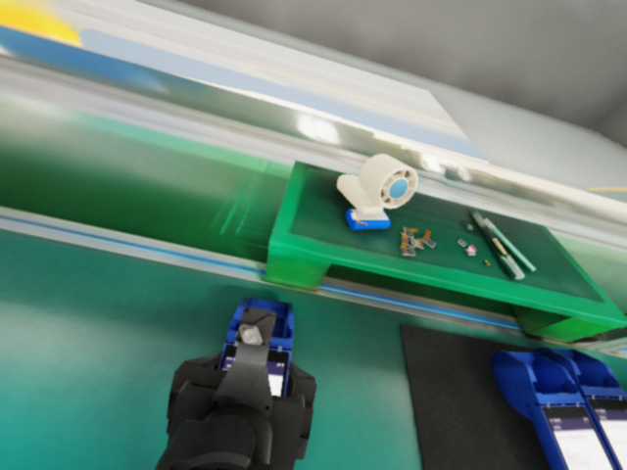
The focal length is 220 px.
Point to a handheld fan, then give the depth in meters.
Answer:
(392, 186), 0.291 meters

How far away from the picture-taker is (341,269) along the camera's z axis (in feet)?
1.444

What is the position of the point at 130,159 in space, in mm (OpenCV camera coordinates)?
(-425, -177, 515)

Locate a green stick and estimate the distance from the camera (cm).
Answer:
(506, 240), 42.7 cm

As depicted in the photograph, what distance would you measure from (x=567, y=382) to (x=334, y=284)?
36.5cm

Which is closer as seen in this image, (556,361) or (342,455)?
(342,455)

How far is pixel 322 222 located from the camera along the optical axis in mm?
361

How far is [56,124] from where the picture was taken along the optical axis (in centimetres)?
53.6

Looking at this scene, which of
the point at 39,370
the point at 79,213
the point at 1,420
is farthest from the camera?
the point at 79,213

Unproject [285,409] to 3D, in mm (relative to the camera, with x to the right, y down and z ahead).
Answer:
(-23, 143, 181)

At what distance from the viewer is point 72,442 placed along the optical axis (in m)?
0.224

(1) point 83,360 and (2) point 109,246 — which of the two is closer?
(1) point 83,360

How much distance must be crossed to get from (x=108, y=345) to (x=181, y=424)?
8.44 inches

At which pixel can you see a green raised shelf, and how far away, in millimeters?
(308, 251), 318 millimeters

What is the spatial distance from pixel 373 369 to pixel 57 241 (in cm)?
53.2

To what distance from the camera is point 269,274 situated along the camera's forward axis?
0.375 metres

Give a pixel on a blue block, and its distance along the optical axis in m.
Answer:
(373, 222), 0.360 m

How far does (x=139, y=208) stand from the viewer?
431mm

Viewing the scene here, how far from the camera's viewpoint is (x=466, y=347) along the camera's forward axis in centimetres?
38.3

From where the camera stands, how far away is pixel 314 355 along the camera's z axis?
0.325 m

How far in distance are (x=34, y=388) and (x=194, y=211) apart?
1.010 ft
